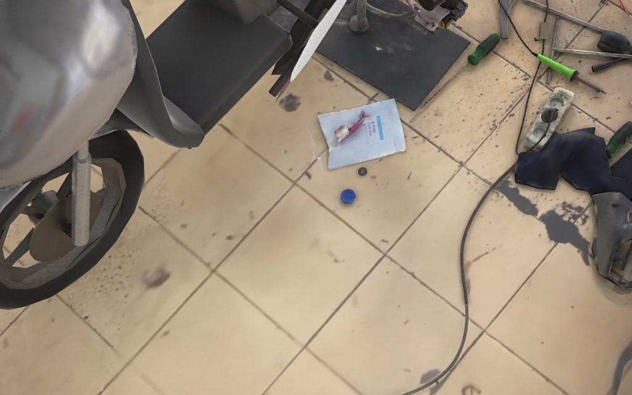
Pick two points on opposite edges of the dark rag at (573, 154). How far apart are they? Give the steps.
True size ~ 14.6 cm
Edges: (572, 186), (575, 129)
Size in the image = sqrt((575 - 572)**2 + (186 - 129)**2) = 57 px
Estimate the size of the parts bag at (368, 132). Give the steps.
True size ~ 19.4 cm
Edges: (326, 141), (401, 125)
Size in the image = sqrt((401 - 326)**2 + (141 - 125)**2) = 77 px
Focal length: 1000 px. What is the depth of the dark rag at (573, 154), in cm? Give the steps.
Depth = focal length * true size / size in the image = 1000 * 14.6 / 57 = 256.1 cm
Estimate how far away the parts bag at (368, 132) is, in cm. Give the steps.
Depth = focal length * true size / size in the image = 1000 * 19.4 / 77 = 251.9 cm
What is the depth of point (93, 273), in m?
2.470
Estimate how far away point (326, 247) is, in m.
2.419
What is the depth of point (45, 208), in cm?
221.7
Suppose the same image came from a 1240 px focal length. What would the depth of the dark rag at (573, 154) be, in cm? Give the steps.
Depth = focal length * true size / size in the image = 1240 * 14.6 / 57 = 317.6 cm
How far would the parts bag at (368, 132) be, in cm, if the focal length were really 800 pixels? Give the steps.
Depth = focal length * true size / size in the image = 800 * 19.4 / 77 = 201.6 cm
